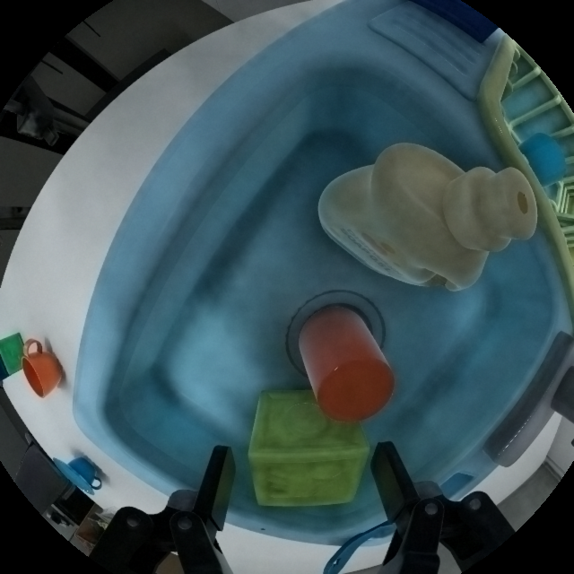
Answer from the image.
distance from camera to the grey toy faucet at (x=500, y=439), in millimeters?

64 millimeters

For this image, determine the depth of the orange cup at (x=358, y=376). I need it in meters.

0.08 meters

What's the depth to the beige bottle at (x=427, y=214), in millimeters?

42 millimeters

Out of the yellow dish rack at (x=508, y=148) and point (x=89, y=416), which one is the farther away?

point (x=89, y=416)

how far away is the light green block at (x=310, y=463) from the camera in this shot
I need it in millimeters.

83 millimeters

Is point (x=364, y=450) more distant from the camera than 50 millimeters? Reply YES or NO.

YES

